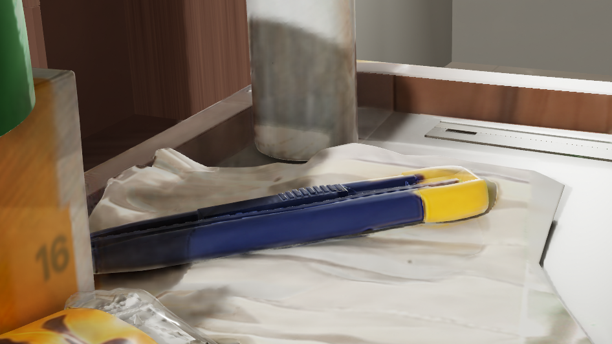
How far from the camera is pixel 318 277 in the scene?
1.152ft

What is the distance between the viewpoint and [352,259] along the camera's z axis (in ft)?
1.197

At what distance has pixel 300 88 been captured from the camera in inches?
18.39

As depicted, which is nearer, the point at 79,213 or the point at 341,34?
the point at 79,213

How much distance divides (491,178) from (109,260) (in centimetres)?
15.5

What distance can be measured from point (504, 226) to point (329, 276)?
78 mm

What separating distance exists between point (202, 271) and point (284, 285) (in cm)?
2.9

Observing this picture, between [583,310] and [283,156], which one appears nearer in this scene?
[583,310]

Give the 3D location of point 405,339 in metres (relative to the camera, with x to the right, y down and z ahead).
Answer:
(0.029, 0.050, 0.309)

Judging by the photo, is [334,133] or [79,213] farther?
[334,133]

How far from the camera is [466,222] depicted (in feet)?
1.286

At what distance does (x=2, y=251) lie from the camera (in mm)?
266

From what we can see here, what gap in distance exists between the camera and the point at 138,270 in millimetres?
356

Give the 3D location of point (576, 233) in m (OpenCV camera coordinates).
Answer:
(0.102, 0.023, 0.394)

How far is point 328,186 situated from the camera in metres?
0.386

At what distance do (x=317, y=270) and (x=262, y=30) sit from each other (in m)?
0.148

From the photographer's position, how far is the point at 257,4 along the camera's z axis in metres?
0.462
